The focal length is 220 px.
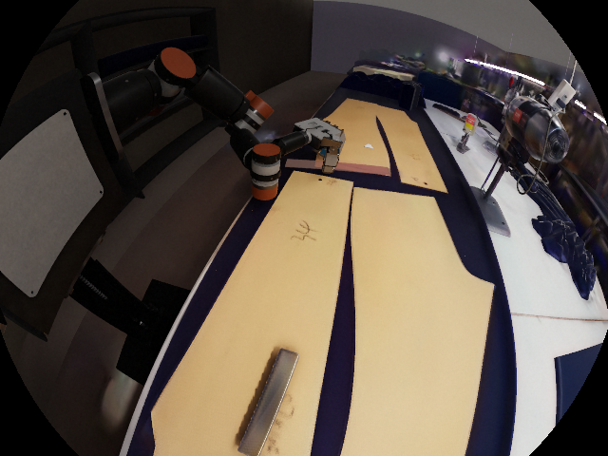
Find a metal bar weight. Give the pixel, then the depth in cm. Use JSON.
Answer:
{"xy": [280, 366], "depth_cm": 30.4}

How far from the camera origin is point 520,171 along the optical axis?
0.427m

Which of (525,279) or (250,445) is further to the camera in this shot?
(525,279)

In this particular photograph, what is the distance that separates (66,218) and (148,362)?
0.810 meters

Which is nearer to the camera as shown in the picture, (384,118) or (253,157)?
(253,157)

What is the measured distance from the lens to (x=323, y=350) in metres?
0.345

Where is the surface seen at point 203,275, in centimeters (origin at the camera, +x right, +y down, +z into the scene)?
(-22.2, 10.6, 44.7)

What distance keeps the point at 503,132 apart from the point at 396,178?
1.514 feet

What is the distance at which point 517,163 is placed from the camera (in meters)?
0.440

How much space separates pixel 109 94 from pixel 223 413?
0.607m

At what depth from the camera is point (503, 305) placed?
0.379 meters

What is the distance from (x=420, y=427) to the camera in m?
0.235

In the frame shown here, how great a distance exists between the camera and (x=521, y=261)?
47.7 cm

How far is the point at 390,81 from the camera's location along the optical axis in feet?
5.350

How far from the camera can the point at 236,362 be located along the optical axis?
32.3 centimetres

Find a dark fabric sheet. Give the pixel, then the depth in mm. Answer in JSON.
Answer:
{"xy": [339, 379], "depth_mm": 314}

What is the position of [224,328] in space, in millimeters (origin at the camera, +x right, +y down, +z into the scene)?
(-148, 187, 365)

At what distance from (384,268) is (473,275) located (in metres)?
0.264

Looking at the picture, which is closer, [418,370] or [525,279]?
[418,370]

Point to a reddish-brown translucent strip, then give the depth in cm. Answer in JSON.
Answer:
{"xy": [365, 167], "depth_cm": 73.5}
